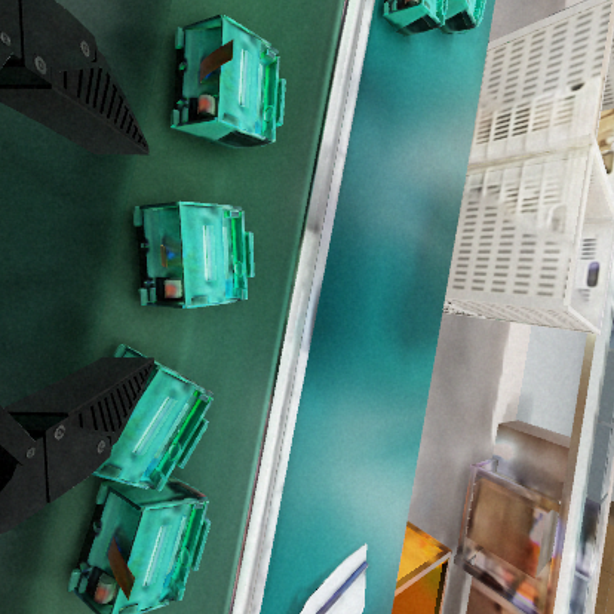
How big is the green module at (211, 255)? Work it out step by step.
Physical size ≈ 8.4 cm
Edges: (138, 255), (253, 255)
Size in the image = 253 - 138 = 115 px
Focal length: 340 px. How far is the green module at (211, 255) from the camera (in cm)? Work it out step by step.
Distance = focal length · physical size / size in the image = 340 · 8.4 / 115 = 24.8 cm
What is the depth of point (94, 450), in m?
0.128
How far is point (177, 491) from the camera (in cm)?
25.7
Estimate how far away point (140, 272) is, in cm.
24.9
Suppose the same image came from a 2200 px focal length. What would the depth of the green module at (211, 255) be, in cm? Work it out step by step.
Distance = focal length · physical size / size in the image = 2200 · 8.4 / 115 = 160.7 cm
